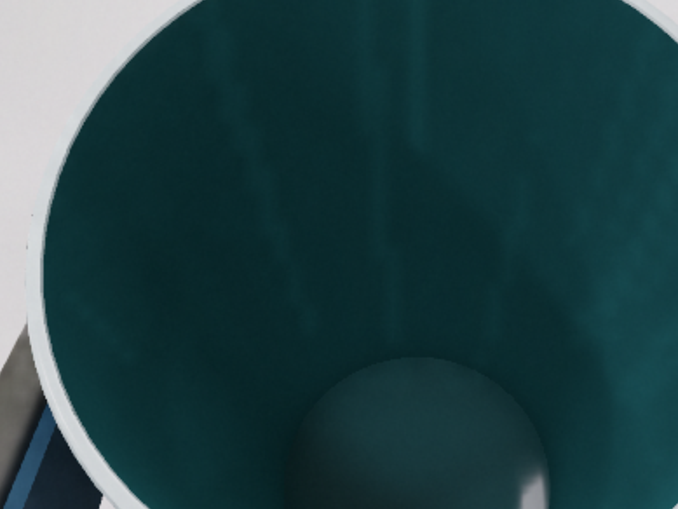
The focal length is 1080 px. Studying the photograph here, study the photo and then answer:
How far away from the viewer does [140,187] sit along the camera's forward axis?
0.14 meters

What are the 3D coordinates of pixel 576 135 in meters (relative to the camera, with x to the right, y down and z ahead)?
(0.034, -0.017, 0.155)

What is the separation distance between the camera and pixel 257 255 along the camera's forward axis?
0.18 meters

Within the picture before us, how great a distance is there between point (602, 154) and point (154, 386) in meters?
0.07

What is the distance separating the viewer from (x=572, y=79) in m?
0.15

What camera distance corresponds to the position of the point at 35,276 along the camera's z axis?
0.385 feet

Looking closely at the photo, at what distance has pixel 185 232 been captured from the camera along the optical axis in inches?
6.28

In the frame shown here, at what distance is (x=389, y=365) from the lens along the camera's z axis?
0.781ft

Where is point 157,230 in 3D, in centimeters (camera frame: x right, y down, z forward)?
(-2.5, -0.3, 15.2)

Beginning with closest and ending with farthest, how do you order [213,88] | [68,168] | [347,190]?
[68,168], [213,88], [347,190]

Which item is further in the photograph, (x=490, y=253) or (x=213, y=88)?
(x=490, y=253)

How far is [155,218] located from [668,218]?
7.0 centimetres

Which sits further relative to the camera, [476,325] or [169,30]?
[476,325]

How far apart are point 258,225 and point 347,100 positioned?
0.091 ft

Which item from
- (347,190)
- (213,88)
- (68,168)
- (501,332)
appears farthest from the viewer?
(501,332)

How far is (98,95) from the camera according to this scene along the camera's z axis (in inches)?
5.00

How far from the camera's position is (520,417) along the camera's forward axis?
0.758 ft

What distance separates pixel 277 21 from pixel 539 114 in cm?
4.1

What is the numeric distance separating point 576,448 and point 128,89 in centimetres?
11.8

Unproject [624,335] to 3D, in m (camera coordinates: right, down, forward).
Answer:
(0.046, 0.013, 0.173)

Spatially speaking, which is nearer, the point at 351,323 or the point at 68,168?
the point at 68,168

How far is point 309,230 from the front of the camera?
18.7cm
